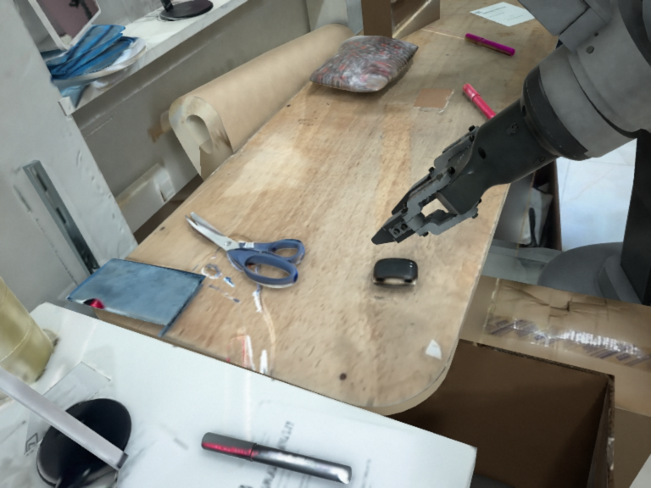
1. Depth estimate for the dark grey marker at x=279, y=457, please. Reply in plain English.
From the lens, the dark grey marker at x=279, y=457 is about 41.0 cm away.
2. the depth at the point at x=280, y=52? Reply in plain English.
The point at x=280, y=52 sits 103.0 cm from the camera.
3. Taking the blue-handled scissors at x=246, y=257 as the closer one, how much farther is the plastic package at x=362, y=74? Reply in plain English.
Relative to the camera, the plastic package at x=362, y=74 is deeper than the blue-handled scissors at x=246, y=257 by 30.1 cm.
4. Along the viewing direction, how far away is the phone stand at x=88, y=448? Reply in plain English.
In camera coordinates, the phone stand at x=88, y=448 has a depth of 41.6 cm.
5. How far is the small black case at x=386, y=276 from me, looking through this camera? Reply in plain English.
Seen from the camera, the small black case at x=386, y=276 lies at a depth of 54.9 cm.
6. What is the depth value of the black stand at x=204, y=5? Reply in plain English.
Relative to the camera, the black stand at x=204, y=5 sits at a depth of 80.2 cm.
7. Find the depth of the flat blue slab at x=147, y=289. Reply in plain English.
Relative to the camera, the flat blue slab at x=147, y=289 sits at a depth of 59.7 cm.
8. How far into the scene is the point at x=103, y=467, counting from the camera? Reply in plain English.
The camera's distance to the point at x=103, y=467 comes out to 43.4 cm.
